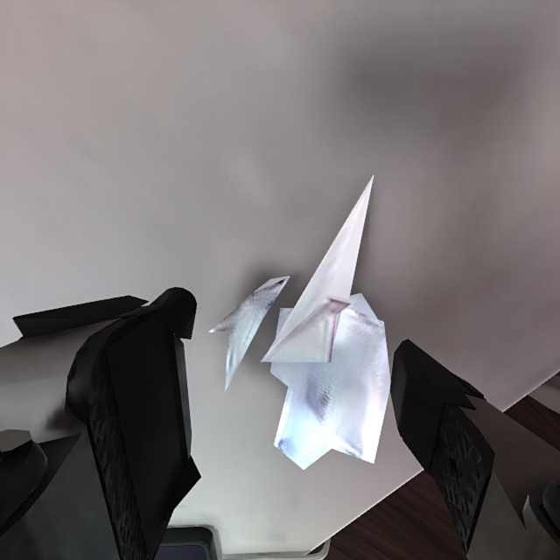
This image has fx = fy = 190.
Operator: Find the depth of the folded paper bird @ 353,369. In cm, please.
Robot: about 7.7 cm
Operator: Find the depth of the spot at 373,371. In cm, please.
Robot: about 7.4 cm
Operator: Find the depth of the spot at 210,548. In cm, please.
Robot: about 13.1 cm
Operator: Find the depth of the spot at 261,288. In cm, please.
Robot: about 8.5 cm
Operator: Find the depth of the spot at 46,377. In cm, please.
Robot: about 2.7 cm
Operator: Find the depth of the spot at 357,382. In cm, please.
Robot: about 7.7 cm
